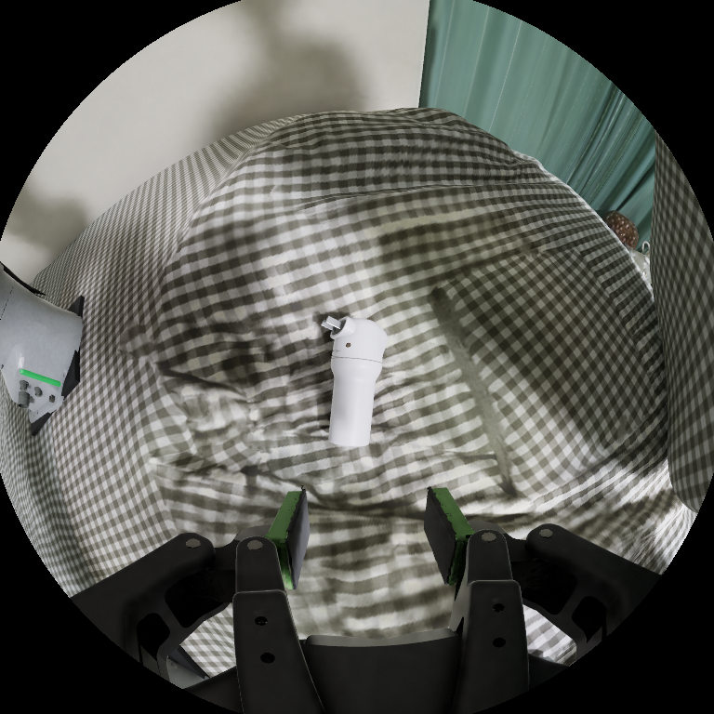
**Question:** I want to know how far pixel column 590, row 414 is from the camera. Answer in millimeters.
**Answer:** approx. 190 millimeters

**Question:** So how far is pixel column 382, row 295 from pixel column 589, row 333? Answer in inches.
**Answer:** approx. 10.0 inches

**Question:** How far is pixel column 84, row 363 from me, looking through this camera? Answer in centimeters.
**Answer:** approx. 21.6 centimeters

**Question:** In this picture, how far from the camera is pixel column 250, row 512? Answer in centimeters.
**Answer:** approx. 16.6 centimeters

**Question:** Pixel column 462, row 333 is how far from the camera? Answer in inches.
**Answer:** approx. 9.7 inches

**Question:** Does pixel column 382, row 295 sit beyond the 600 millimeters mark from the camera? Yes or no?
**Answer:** no

